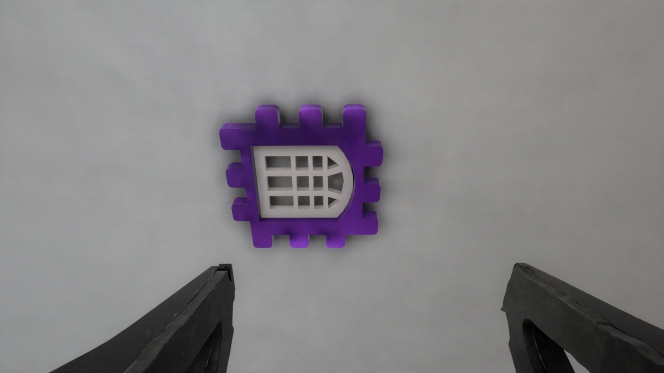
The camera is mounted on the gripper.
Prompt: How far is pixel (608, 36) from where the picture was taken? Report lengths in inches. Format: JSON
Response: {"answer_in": 4}

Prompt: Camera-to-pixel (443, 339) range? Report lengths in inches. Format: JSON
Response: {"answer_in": 7}

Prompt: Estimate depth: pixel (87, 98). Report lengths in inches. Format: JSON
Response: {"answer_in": 5}

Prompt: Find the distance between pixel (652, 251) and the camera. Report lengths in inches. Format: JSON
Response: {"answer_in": 6}

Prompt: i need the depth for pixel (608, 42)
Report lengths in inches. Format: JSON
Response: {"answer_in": 4}

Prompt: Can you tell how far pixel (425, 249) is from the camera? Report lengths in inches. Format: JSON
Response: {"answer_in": 6}

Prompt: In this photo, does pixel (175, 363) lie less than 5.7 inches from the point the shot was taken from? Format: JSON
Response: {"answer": true}

